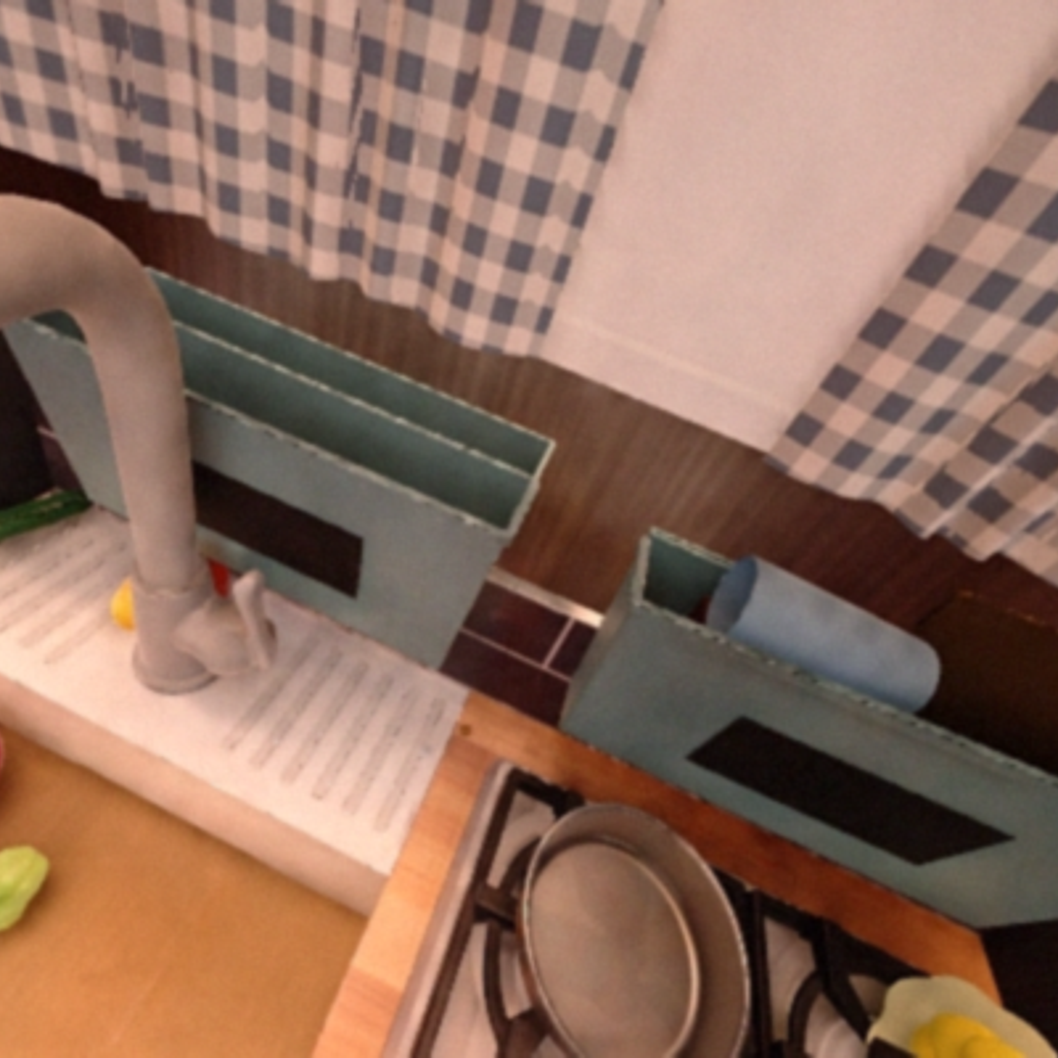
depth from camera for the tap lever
26.0cm.
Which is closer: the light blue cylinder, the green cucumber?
The light blue cylinder.
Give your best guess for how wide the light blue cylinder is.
2.9cm.
